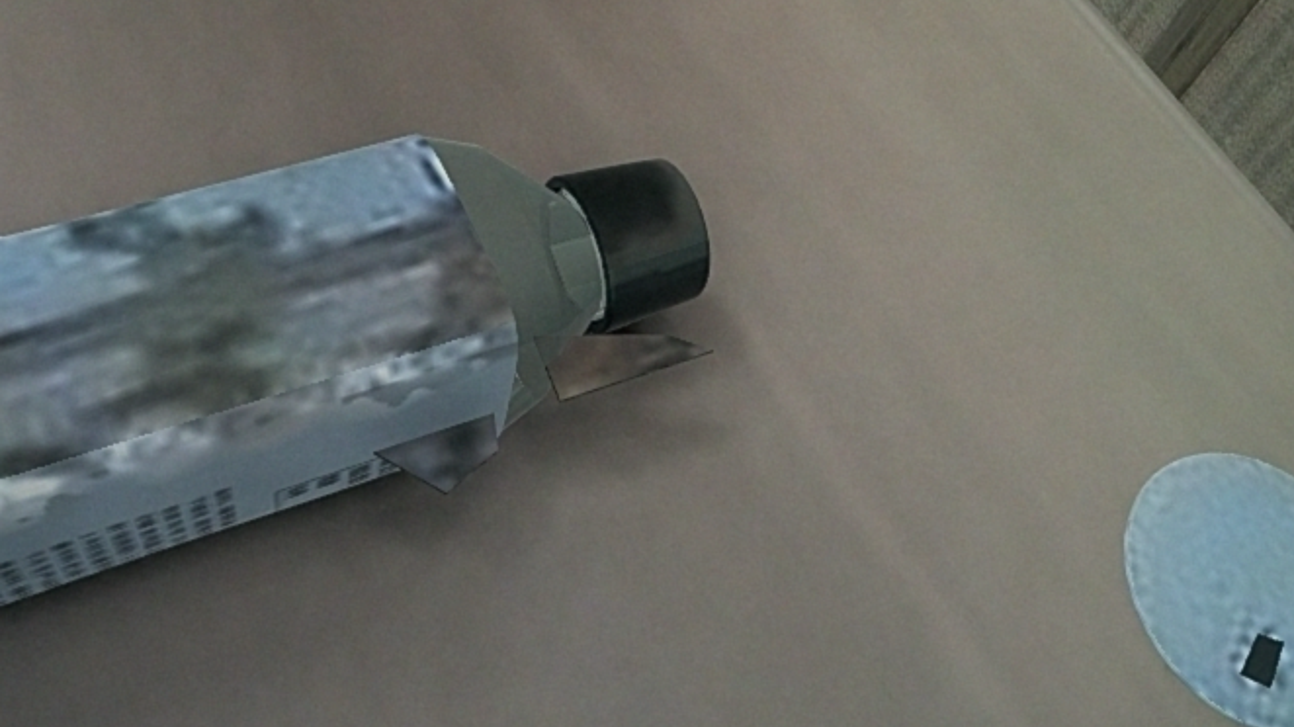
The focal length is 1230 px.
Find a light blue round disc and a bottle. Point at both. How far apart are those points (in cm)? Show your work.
Light blue round disc: at (1251, 571), depth: about 30.9 cm
Bottle: at (131, 342), depth: about 20.9 cm
Offset across the image: about 23.8 cm
Depth offset = 30.9 - 20.9 = 10.0 cm
Distance = sqrt(offset across the image^2 + depth offset^2) = sqrt(23.8^2 + 10.0^2) = 25.8 cm
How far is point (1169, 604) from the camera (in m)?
0.297
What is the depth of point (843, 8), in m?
0.381
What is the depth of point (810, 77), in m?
0.362
